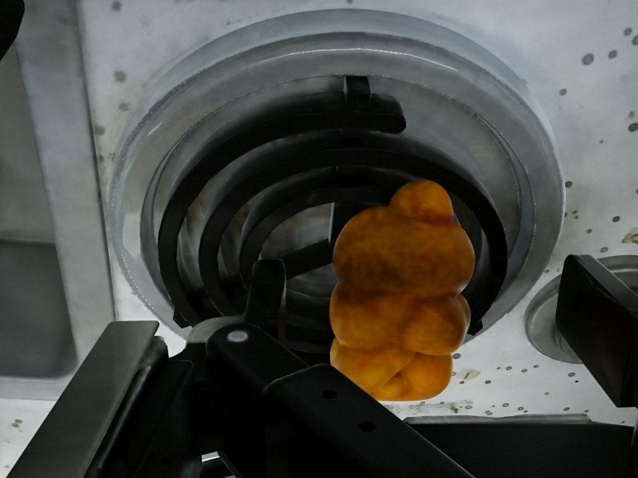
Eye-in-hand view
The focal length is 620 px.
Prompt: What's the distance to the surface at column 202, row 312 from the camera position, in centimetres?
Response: Approximately 19.3 centimetres

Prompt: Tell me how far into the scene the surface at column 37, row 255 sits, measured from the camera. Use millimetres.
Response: Approximately 274 millimetres

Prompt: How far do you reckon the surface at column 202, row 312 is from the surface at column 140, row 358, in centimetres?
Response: Approximately 9.0 centimetres

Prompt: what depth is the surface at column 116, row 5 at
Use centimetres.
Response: Approximately 14.5 centimetres

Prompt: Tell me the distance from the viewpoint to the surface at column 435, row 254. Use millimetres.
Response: Approximately 149 millimetres

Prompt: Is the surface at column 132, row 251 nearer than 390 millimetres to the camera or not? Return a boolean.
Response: True

